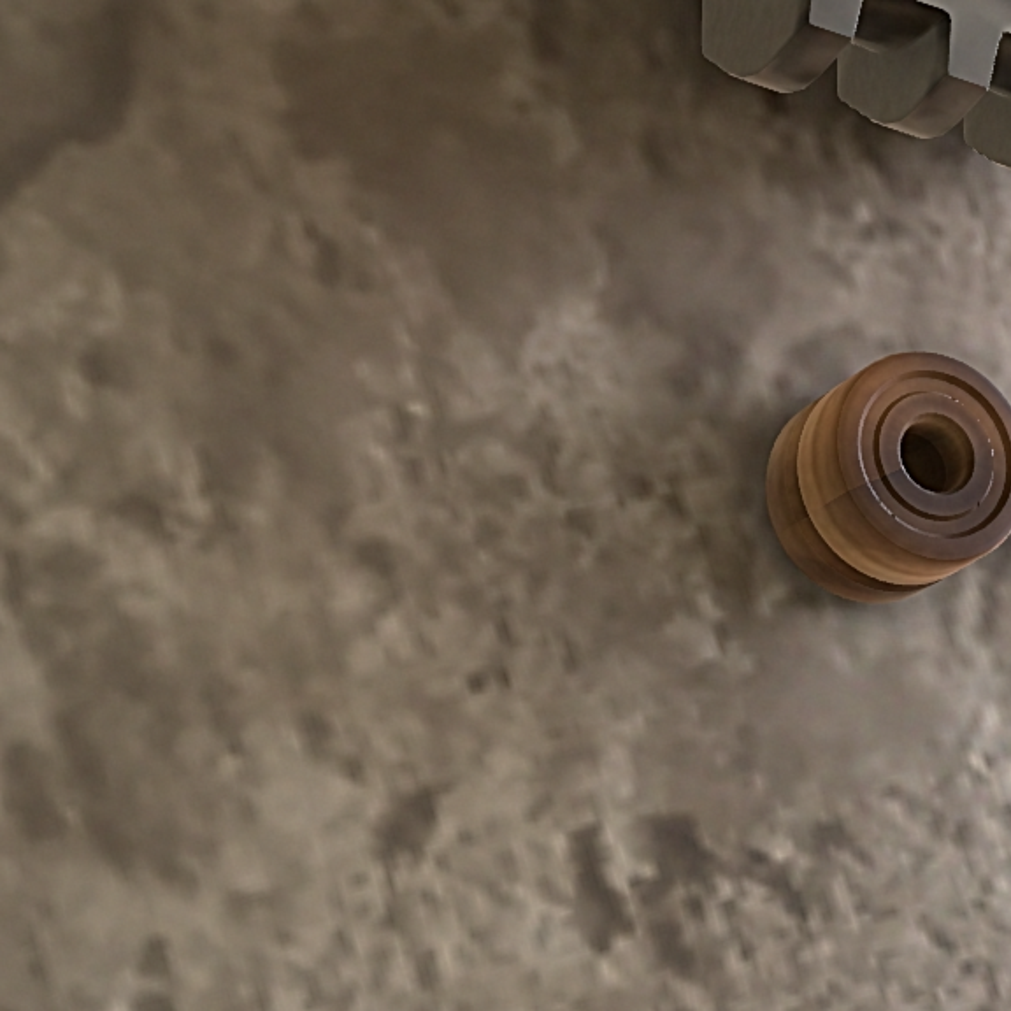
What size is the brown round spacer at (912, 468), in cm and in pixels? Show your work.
Real span ≈ 4.1 cm
Edges: (786, 552), (1010, 405)
Span in the image = √((1010 − 786)² + (552 − 405)²) = 268 px
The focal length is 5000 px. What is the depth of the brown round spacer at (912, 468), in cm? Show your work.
Distance = focal length × real span / span in the image = 5000 × 4.1 / 268 = 76.5 cm
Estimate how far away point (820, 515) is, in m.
0.749
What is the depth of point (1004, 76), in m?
0.761
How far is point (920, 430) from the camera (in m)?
0.756
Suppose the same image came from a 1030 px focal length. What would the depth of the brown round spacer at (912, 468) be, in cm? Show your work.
Distance = focal length × real span / span in the image = 1030 × 4.1 / 268 = 15.8 cm
